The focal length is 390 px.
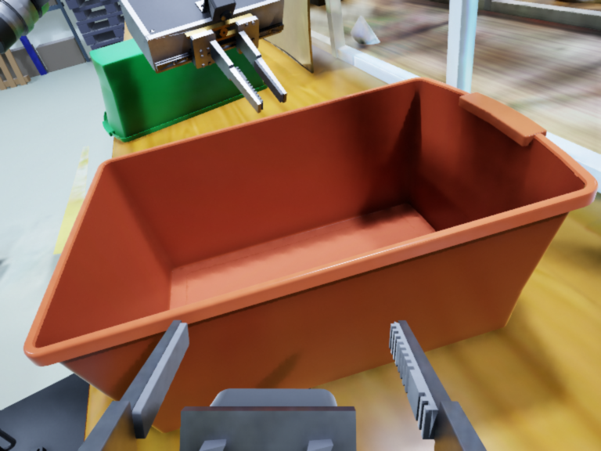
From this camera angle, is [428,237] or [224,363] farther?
[224,363]

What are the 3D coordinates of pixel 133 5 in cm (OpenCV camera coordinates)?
(-17.3, -22.8, 40.8)

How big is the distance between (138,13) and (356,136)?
0.844 ft

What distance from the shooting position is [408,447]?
25.7 centimetres

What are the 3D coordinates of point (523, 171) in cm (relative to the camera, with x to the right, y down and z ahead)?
(15.8, -3.8, 27.7)

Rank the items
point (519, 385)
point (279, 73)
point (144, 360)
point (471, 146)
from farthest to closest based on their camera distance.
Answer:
point (279, 73) → point (471, 146) → point (519, 385) → point (144, 360)

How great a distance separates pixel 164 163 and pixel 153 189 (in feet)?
0.100

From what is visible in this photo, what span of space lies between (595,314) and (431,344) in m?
0.132

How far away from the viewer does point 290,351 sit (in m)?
0.257

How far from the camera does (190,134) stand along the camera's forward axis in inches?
28.78

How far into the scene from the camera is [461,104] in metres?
0.332

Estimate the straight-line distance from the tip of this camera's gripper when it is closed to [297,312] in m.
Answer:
0.051

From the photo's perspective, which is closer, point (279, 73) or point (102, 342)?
point (102, 342)

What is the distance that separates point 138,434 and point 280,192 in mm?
306

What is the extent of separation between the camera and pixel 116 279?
0.310m

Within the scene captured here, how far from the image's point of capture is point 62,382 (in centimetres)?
97.6

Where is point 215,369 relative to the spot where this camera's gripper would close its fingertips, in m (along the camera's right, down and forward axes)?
(-0.049, 0.042, 0.070)

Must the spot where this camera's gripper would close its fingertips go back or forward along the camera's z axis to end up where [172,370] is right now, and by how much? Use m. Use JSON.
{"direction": "back", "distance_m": 0.023}

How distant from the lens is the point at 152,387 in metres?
0.137

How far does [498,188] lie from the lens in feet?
1.002

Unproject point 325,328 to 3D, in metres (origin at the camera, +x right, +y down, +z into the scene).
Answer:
(0.016, 0.065, 0.248)

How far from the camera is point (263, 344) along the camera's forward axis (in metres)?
0.244

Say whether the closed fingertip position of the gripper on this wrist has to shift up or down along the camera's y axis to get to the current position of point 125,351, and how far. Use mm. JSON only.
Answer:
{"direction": "down", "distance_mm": 21}

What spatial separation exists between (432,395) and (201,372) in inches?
6.36

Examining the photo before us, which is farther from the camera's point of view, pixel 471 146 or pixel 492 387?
pixel 471 146

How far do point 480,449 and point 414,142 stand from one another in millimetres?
345

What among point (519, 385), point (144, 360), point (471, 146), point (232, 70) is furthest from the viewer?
point (232, 70)
